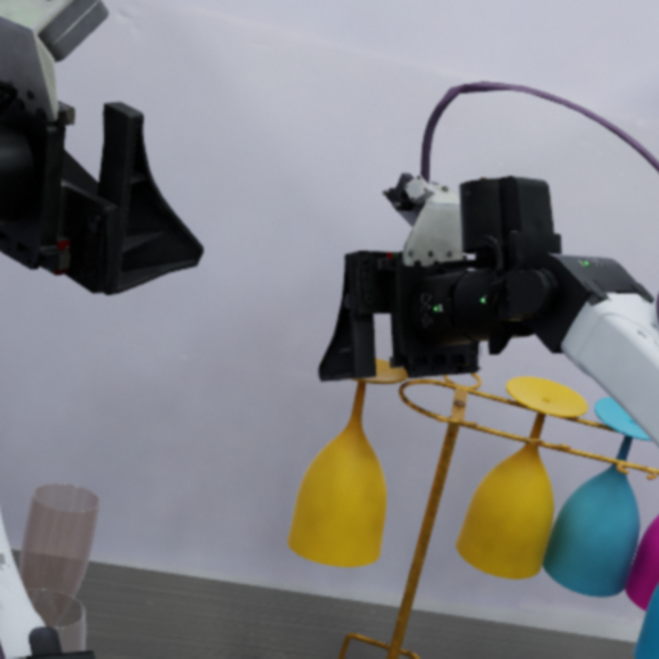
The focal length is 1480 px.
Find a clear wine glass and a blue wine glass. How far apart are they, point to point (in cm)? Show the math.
Clear wine glass: at (69, 511), depth ≈ 116.3 cm
Blue wine glass: at (581, 540), depth ≈ 133.4 cm
Gap across the image ≈ 41.8 cm
Depth gap = 133.4 - 116.3 = 17.1 cm
Straight-line distance = sqrt(gap across the image^2 + depth gap^2) = sqrt(41.8^2 + 17.1^2) = 45.2 cm
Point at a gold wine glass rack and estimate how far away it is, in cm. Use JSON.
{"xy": [392, 649], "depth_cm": 133.7}
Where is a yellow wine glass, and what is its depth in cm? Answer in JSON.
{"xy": [357, 490], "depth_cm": 125.6}
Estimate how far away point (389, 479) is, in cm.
161.6
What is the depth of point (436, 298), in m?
1.16
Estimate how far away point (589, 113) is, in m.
1.17
